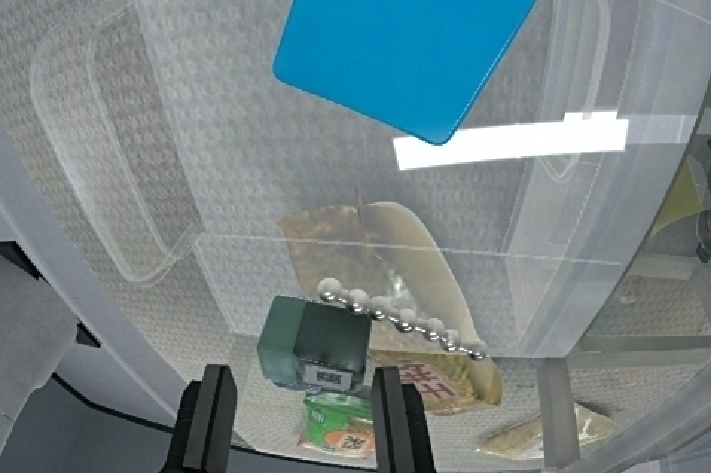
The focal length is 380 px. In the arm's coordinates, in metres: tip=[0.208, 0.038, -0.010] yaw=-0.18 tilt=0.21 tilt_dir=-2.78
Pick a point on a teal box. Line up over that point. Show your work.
Teal box: at (298, 356)
Spot straight below the gripper: (305, 375)
Offset right in the image ≈ -0.002 m
Offset up in the image ≈ 0.012 m
Image right, in the arm's axes = (cos(yaw), sin(yaw)) = (cos(-0.18), sin(-0.18)) = (0.984, -0.179)
Image up, in the arm's axes = (-sin(yaw), cos(yaw)) = (0.179, 0.984)
Move = offset right × image right + offset up × image up = -0.002 × (0.984, -0.179) + 0.012 × (0.179, 0.984) = (0.000, 0.012) m
New position = tip + move = (0.208, 0.038) + (0.000, 0.012) = (0.208, 0.050) m
Distance to move = √(0.000² + 0.012²) = 0.012 m
Lined up already (within 0.02 m)? 0.012 < 0.02, so yes
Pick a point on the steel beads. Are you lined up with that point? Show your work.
Steel beads: at (380, 304)
Spot straight below the gripper: (305, 375)
Offset right in the image ≈ 0.021 m
Offset up in the image ≈ 0.021 m
Image right, in the arm's axes = (cos(yaw), sin(yaw)) = (cos(-0.18), sin(-0.18)) = (0.984, -0.179)
Image up, in the arm's axes = (-sin(yaw), cos(yaw)) = (0.179, 0.984)
Move = offset right × image right + offset up × image up = 0.021 × (0.984, -0.179) + 0.021 × (0.179, 0.984) = (0.024, 0.017) m
New position = tip + move = (0.208, 0.038) + (0.024, 0.017) = (0.232, 0.055) m
Distance to move = √(0.024² + 0.017²) = 0.029 m
Lined up (within 0.02 m)? 0.029 ≥ 0.02, so no
